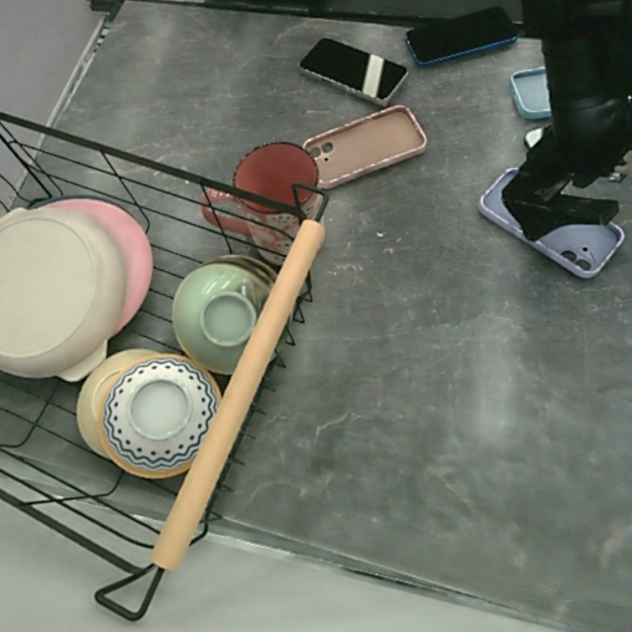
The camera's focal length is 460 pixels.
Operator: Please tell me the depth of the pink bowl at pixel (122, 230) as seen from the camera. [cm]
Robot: Roughly 53.4 cm.
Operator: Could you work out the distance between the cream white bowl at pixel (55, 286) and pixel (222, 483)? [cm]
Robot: Roughly 27.0 cm.
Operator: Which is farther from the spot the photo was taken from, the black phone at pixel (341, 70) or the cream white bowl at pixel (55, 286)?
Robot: The black phone.
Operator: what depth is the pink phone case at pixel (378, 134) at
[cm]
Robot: Roughly 61.1 cm.
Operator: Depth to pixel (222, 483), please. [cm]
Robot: Roughly 45.3 cm.
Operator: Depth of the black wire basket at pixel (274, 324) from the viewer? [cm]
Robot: Roughly 31.9 cm.
